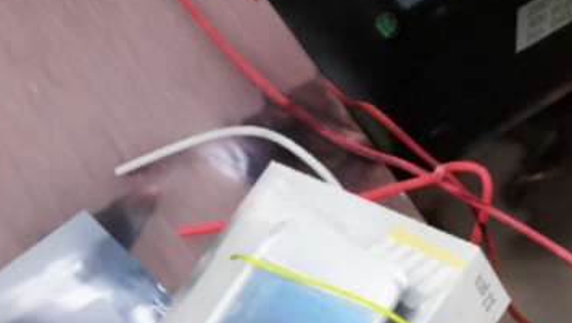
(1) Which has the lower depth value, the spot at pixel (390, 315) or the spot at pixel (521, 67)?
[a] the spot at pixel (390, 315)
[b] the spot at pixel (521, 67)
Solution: [a] the spot at pixel (390, 315)
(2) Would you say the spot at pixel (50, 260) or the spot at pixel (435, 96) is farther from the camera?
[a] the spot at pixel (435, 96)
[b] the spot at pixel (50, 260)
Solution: [a] the spot at pixel (435, 96)
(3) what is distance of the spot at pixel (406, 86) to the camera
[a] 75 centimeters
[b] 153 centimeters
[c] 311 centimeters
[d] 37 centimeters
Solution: [b] 153 centimeters
